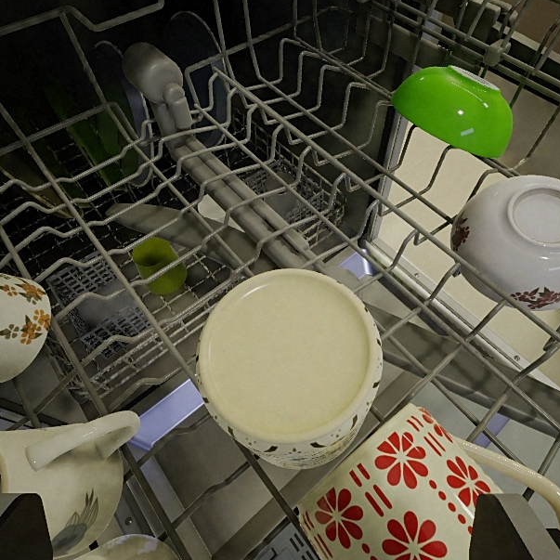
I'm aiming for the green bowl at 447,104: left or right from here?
right
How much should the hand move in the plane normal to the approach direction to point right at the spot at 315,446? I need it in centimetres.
1.4 cm right, 3.2 cm down
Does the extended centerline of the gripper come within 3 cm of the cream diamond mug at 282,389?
yes
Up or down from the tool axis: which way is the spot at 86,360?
down
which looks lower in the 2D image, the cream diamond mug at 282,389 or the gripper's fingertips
the gripper's fingertips
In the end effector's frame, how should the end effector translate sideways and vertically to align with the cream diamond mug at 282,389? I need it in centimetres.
0.2 cm right, 1.7 cm down
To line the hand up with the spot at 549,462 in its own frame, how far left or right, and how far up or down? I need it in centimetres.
14.5 cm right, 8.9 cm down
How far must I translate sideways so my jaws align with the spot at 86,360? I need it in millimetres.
120 mm left
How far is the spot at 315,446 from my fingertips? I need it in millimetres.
about 64 mm
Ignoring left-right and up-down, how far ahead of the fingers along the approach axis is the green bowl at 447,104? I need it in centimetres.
about 24.9 cm
